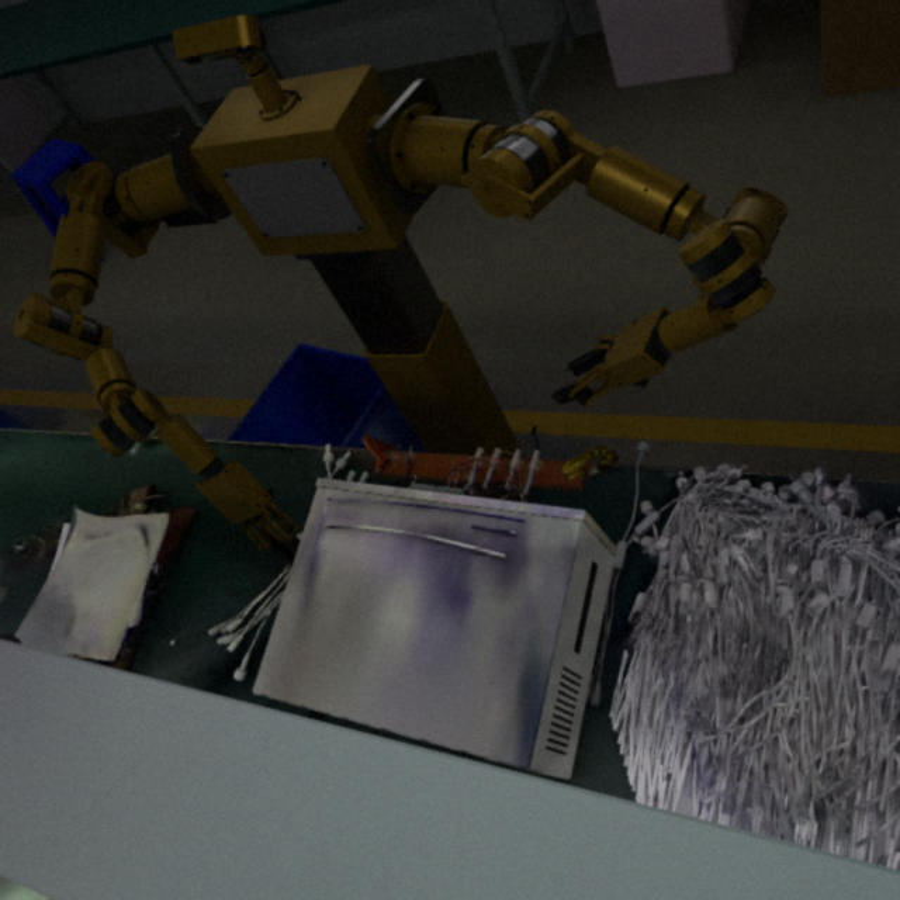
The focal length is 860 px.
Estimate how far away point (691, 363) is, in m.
2.495
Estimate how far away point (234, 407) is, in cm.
313.8
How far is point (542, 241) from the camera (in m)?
3.060
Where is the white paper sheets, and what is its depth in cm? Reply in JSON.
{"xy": [93, 550], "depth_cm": 173.2}
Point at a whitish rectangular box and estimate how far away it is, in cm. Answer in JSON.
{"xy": [422, 660], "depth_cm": 114.1}
